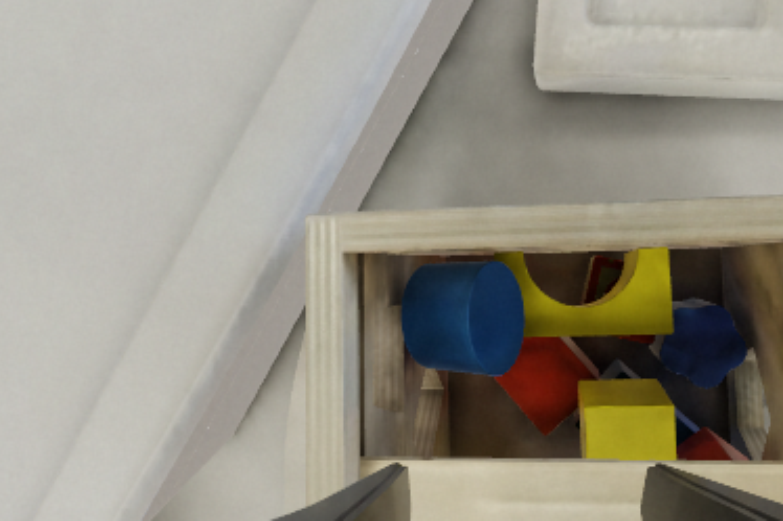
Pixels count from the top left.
does the gripper need to shift right to line up with the dark blue block at (x=696, y=344)
Write 1 for yes and 0 for no. -> 1
How much do I need to move up or down, in my own frame, to center the gripper on the point at (x=49, y=204), in centimetres? Tell me briefly. -> Around 0.4 cm up, I think.
How far in front of the tool tip does the dark blue block at (x=696, y=344) sit along the gripper's axis, ignoring sideways offset, in centimetres? Tell me briefly. -> Roughly 11.0 cm ahead of the tips.
Current distance from fingertips to the blue block at (x=476, y=298), in centimetres? Tell me briefly. -> About 8.7 cm straight-line.
Which way should I jog the tool to line it up with the point at (x=28, y=390), left or right? Answer in a sentence. -> That's left.
Estimate depth: the point at (x=756, y=298). Answer in centimetres. Answer in a sentence. -> It's 22.1 cm away.
